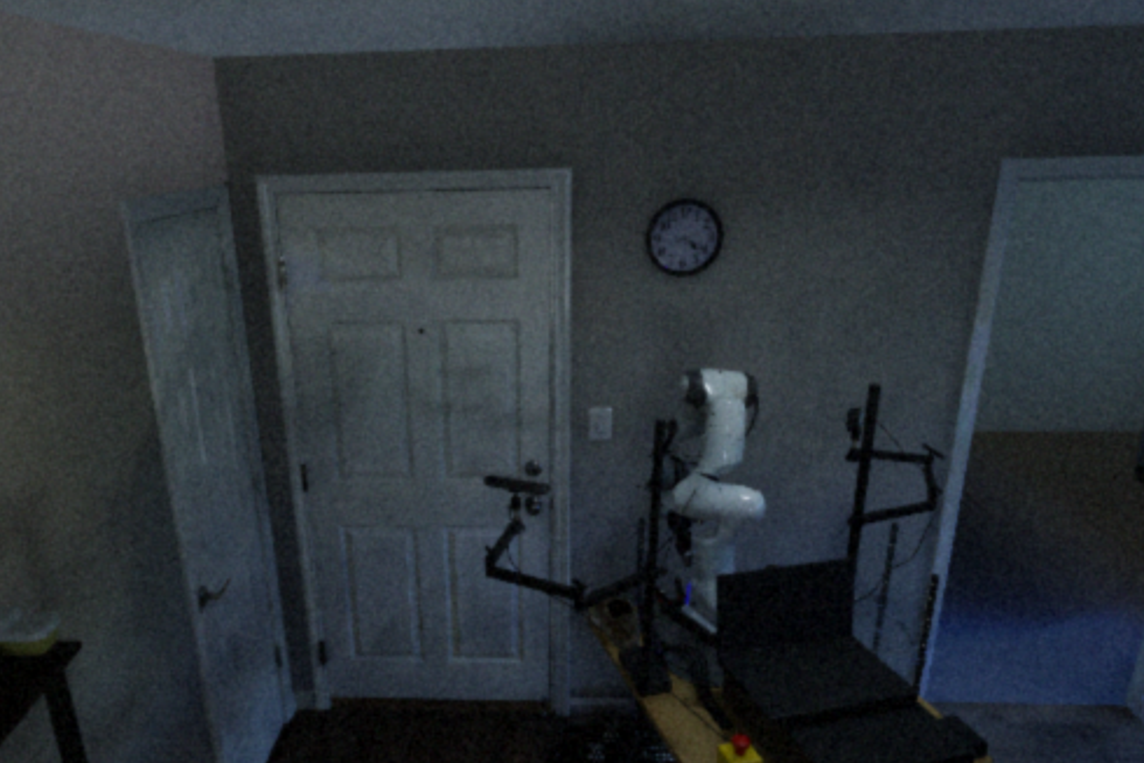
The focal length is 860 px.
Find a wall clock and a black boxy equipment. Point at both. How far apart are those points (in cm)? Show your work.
Wall clock: pixel (671, 239), depth ≈ 282.0 cm
Black boxy equipment: pixel (811, 635), depth ≈ 214.3 cm
Offset in the image plane ≈ 117.8 cm
Depth offset = 282.0 - 214.3 = 67.7 cm
Straight-line distance = √(offset in the image plane² + depth offset²) = √(117.8² + 67.7²) = 135.9 cm
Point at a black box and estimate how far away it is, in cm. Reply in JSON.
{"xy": [832, 761], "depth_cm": 179.0}
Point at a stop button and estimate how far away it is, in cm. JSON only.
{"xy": [741, 759], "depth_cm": 184.9}
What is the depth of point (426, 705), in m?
3.570
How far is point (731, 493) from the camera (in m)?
2.349
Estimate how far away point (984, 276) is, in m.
2.799
